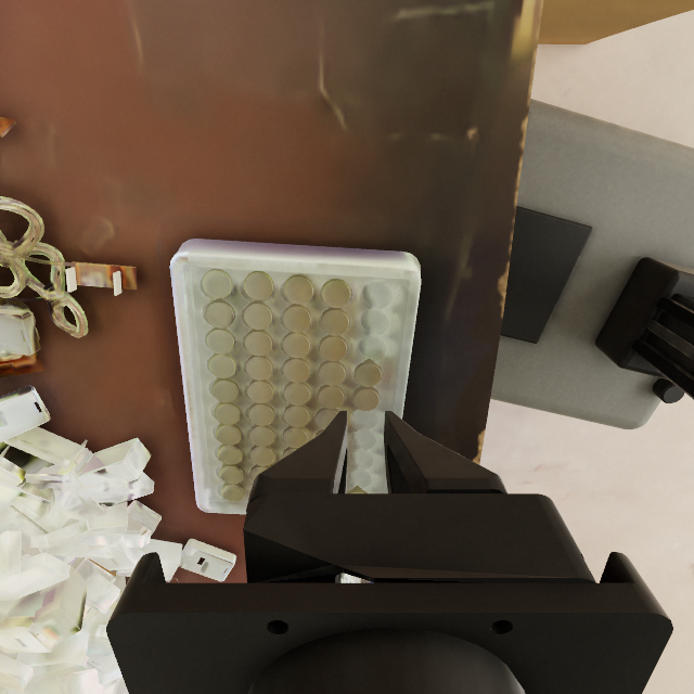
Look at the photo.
(1) Say the depth of the round tan disc located at [362, 401].
Solution: about 19.4 cm
(2) If I'm looking through this camera, how far away is point [161, 544]?
Solution: about 24.0 cm
(3) Find the distance between point [9, 684] and the round tan disc located at [362, 401].
Solution: about 20.7 cm
(4) In terms of distance from the camera, does point [573, 360] exceed point [522, 657]?
Solution: yes
